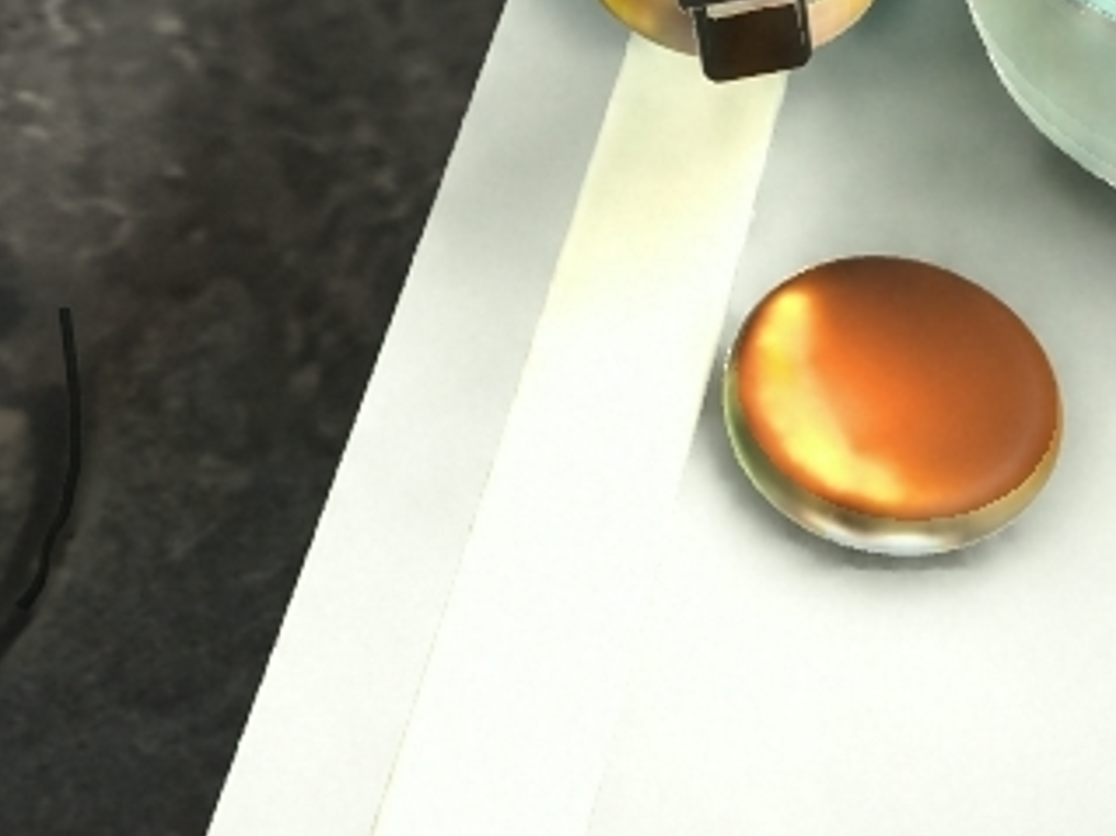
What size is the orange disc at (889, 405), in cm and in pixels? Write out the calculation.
Actual size ≈ 6.5 cm
Opposite edges: (724, 405), (1063, 405)
Size in the image = 1063 - 724 = 339 px
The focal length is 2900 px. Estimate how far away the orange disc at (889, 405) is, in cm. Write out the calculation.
Distance from the camera = focal length · actual size / size in the image = 2900 · 6.5 / 339 = 55.6 cm
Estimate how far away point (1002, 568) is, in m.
0.543
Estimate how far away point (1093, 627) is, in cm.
53.4
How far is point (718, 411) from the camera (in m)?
0.567
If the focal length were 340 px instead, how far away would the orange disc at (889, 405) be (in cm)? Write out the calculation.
Distance from the camera = focal length · actual size / size in the image = 340 · 6.5 / 339 = 6.5 cm
